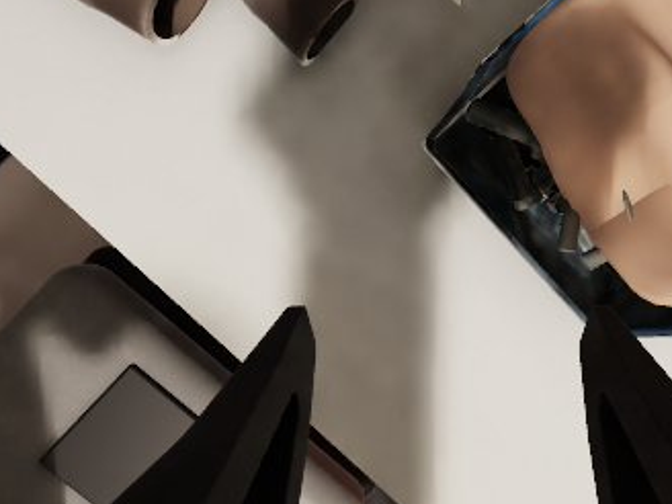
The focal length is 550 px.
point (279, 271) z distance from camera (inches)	9.1
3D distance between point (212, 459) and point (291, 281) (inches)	6.3
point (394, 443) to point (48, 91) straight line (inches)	7.6
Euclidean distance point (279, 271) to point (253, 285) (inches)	0.5
